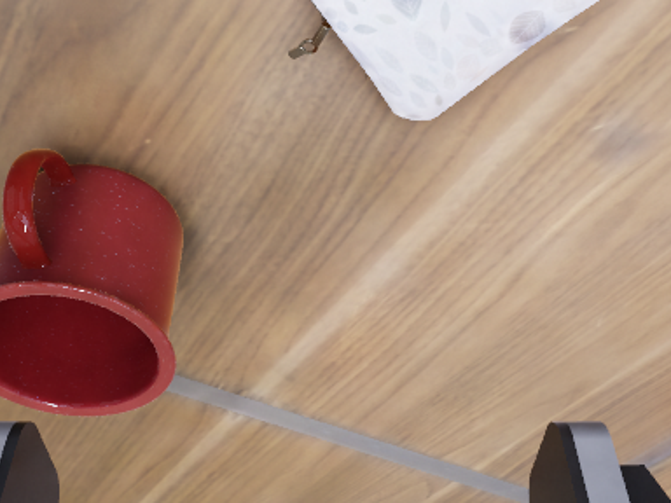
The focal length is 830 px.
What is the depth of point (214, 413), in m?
0.52
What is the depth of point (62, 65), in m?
0.33
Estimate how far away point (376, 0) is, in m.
0.30
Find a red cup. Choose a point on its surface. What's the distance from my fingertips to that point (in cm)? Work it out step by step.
Where the fingertips would meet: pixel (293, 444), depth ≈ 12.1 cm
Red cup: pixel (105, 351), depth ≈ 38.8 cm
Forward = object depth - fingertip depth = 38.8 - 12.1 = 26.7 cm
Right of the fingertips ≈ -9.7 cm
Down from the fingertips ≈ 1.9 cm
Total distance = √(forward² + right² + down²) = √(26.7² + (-9.7)² + 1.9²) = 28.5 cm
